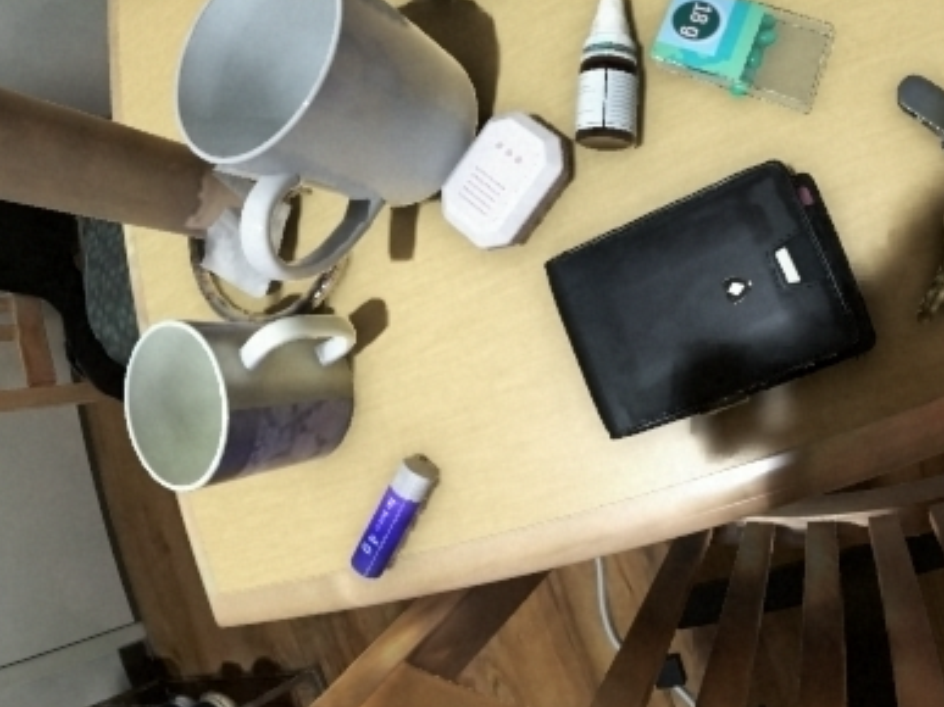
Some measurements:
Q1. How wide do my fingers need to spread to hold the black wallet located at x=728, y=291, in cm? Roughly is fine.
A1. approx. 12 cm

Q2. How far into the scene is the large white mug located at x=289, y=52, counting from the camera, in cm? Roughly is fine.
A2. approx. 29 cm

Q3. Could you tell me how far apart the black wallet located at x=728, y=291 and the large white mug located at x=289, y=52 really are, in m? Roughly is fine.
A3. approx. 0.22 m

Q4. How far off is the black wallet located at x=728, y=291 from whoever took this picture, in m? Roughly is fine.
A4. approx. 0.26 m

